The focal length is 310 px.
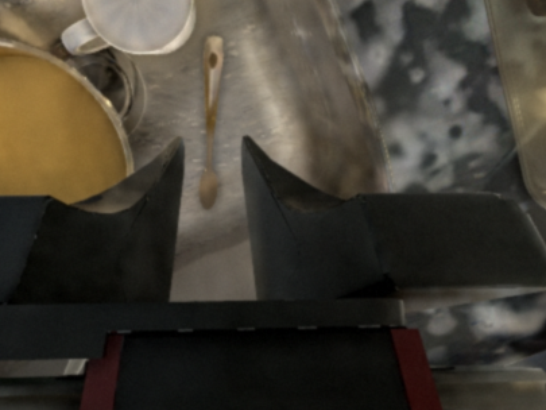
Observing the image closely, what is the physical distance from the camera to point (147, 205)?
3.12 inches

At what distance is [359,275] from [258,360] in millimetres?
16

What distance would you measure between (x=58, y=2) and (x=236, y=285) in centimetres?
31.7

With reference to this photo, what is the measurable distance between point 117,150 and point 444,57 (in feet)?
0.82

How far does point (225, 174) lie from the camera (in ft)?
1.14

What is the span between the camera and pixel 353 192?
250 mm

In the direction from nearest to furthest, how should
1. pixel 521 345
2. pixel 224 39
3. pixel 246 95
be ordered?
1. pixel 521 345
2. pixel 224 39
3. pixel 246 95

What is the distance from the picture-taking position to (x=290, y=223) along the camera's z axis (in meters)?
0.07

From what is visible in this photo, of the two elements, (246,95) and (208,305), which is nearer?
(208,305)

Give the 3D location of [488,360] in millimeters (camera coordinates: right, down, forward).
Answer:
(134, 92, 252)

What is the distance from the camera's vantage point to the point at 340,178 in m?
0.27

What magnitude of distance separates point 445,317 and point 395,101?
5.59 inches

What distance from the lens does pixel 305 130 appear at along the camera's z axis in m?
0.32

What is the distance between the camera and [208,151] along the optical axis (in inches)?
12.85

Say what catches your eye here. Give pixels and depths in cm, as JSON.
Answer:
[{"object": "white mug", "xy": [143, 8], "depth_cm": 19.5}, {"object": "metal spoon", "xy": [216, 54], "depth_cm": 28.7}]

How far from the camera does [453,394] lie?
4.0cm

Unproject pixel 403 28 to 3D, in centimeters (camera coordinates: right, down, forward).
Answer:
(6.2, -8.8, 14.9)

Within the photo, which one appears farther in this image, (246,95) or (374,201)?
(246,95)
